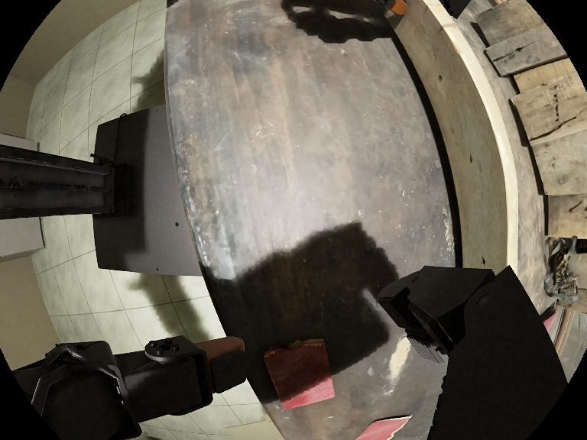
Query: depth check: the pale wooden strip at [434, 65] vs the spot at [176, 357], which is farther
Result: That would be the pale wooden strip at [434, 65].
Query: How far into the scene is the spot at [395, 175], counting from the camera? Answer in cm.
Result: 18.2 centimetres.
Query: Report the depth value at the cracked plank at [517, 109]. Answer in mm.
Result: Close to 167 millimetres.
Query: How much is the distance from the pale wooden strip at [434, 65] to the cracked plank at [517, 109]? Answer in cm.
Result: Close to 19.8 centimetres.
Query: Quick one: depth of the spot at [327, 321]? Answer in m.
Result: Looks like 0.188 metres.
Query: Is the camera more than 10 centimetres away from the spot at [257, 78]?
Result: Yes
